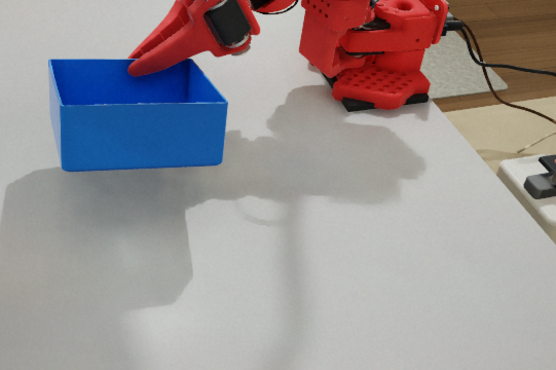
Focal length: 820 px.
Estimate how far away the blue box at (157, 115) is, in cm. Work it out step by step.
Real size ~ 11.6 cm
Edge pixels: (50, 115), (227, 115)
Size in the image = 227 - 50 = 177 px
Distance from the camera = focal length * real size / size in the image = 820 * 11.6 / 177 = 53.7 cm
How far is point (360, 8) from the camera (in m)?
0.67
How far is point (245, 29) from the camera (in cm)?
60.3
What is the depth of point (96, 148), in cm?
51.8
